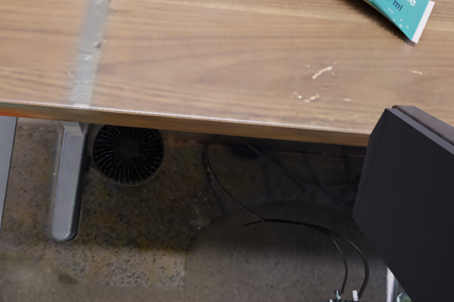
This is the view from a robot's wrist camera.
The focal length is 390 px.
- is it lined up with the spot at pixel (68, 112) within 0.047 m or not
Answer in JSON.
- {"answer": false}
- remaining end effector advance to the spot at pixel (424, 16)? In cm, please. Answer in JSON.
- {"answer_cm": 30.0}
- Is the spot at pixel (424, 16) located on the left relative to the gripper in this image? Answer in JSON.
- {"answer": false}
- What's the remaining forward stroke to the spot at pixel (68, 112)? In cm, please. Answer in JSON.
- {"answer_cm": 22.5}
